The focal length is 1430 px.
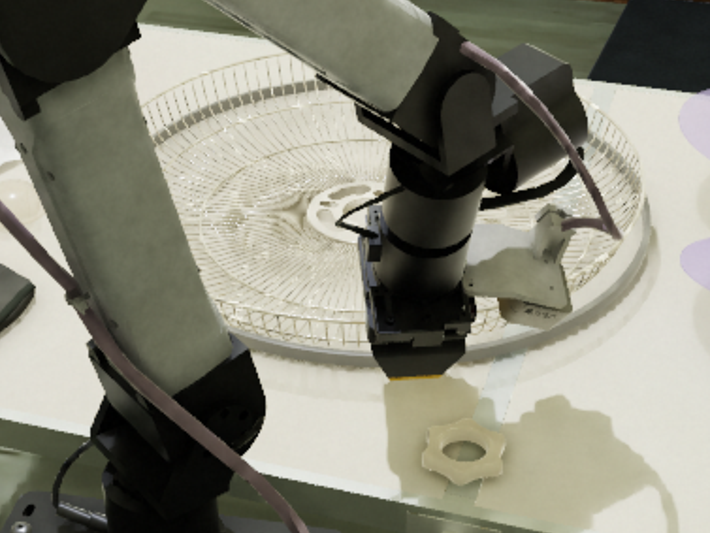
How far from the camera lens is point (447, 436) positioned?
36.66 inches

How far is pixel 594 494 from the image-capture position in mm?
897

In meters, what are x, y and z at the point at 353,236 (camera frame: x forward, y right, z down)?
(1.133, -0.002, -0.024)

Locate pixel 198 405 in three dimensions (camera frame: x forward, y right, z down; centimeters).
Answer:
(73.6, -8.0, 7.2)

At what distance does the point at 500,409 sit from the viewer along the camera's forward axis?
0.97 m

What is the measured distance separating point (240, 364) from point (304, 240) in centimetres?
40.1

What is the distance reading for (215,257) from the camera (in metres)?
1.12

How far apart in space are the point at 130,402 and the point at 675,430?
0.39 m

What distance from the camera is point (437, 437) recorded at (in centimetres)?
92.9

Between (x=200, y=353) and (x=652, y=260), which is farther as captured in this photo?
(x=652, y=260)

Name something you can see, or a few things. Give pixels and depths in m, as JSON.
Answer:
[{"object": "cream nut ring", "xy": [464, 471], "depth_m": 0.900}]

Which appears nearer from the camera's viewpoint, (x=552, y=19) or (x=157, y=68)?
(x=157, y=68)

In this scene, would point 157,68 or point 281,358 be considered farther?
point 157,68

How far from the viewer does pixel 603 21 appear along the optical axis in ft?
9.24

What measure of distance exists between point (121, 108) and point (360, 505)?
14.37 inches

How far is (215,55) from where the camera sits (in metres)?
1.43

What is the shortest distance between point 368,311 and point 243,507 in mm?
828

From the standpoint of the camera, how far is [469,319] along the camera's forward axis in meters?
0.87
